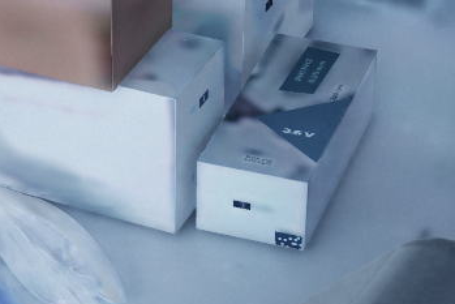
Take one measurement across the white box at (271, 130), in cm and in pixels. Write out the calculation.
Actual size ≈ 16.0 cm
Opposite edges: (228, 109), (345, 168)
Size in the image = √((345 − 228)² + (168 − 109)²) = 131 px
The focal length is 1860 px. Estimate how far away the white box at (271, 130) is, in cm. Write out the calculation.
Distance from the camera = focal length × actual size / size in the image = 1860 × 16.0 / 131 = 227.2 cm
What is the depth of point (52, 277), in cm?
202.9
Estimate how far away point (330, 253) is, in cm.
207.4
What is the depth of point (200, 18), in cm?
224.7
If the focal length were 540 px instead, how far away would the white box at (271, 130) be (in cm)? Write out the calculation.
Distance from the camera = focal length × actual size / size in the image = 540 × 16.0 / 131 = 66.0 cm
